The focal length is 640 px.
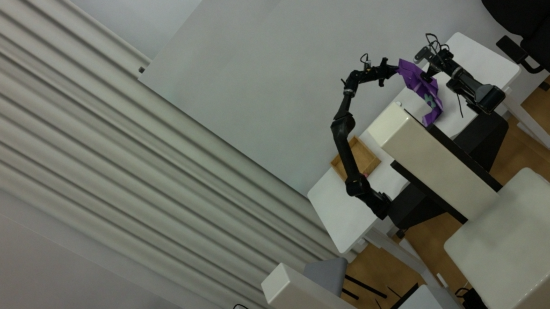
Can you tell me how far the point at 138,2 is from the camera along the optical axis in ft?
10.304

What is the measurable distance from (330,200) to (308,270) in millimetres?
549

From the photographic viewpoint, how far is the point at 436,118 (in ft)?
10.097

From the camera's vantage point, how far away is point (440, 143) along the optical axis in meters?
2.354

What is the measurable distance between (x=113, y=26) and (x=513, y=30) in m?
2.040

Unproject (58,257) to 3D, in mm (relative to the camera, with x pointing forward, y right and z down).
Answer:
(3342, -1137, 542)

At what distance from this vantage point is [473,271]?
2437 mm

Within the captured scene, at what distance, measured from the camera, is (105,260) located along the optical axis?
3.497 meters

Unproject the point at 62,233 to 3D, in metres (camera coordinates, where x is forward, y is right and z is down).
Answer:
(3.404, -1.138, 0.423)

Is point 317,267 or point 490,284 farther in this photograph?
point 317,267

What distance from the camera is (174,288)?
12.447 feet

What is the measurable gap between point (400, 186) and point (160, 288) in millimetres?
1550

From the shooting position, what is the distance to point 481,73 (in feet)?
9.935

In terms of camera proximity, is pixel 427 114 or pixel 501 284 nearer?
pixel 501 284

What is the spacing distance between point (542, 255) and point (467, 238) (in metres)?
0.345

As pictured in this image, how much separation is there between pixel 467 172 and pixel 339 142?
1.850 ft

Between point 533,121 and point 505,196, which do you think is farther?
point 533,121

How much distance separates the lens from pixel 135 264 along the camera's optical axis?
370.0 cm

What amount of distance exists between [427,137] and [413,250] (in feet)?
5.132

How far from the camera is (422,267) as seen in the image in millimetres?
3562

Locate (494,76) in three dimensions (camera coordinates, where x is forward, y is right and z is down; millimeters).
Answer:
(2951, 1016, -362)

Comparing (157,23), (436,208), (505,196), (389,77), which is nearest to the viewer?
(505,196)

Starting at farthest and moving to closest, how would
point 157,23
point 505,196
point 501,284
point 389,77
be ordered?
point 157,23
point 389,77
point 505,196
point 501,284
